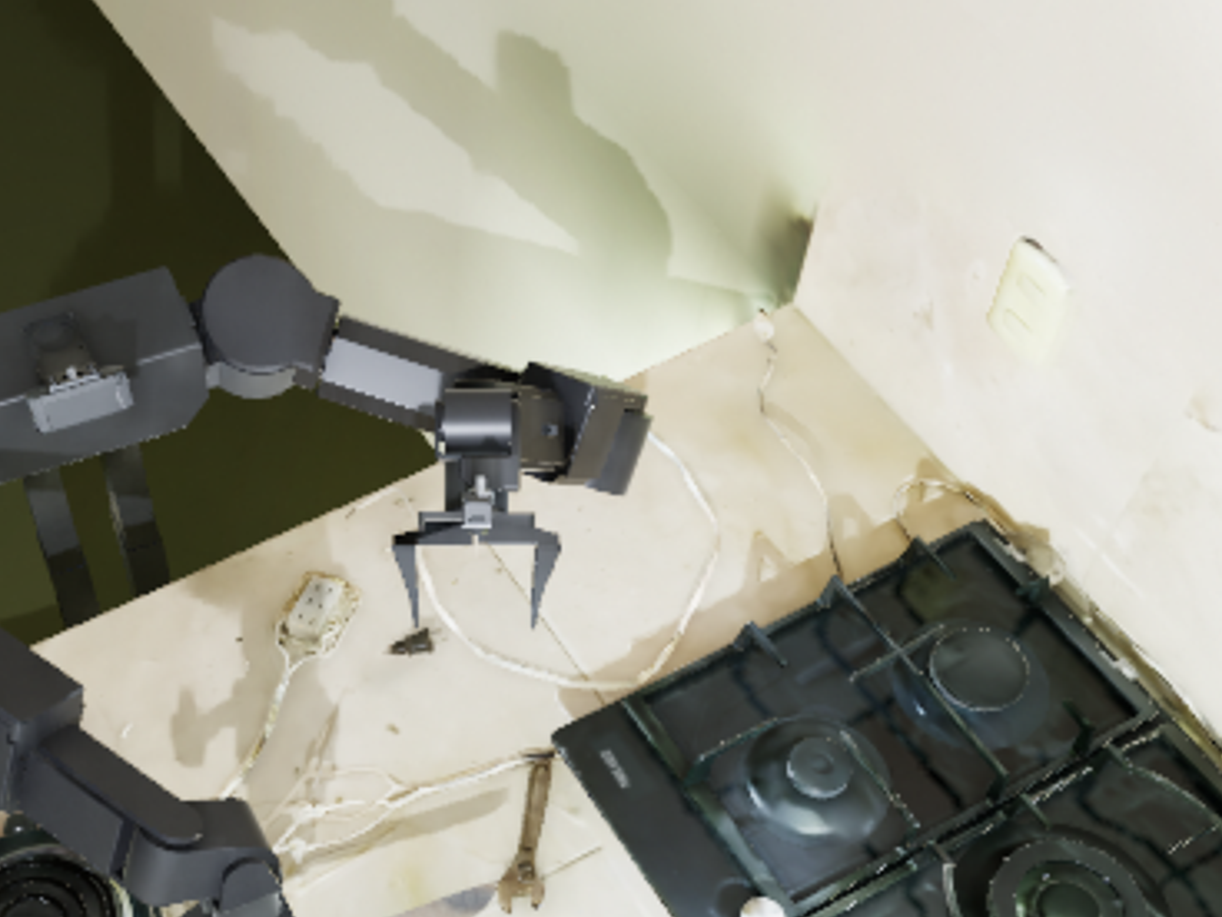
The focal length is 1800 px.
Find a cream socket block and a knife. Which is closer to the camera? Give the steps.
Cream socket block: at (330, 599), depth ≈ 189.1 cm
Knife: at (453, 915), depth ≈ 160.8 cm
Comparison: 160.8 < 189.1
Closer to the camera: knife
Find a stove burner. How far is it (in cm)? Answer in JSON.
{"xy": [1120, 892], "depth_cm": 162.1}
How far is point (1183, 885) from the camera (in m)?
1.66
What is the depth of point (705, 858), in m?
1.69
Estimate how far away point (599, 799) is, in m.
1.73
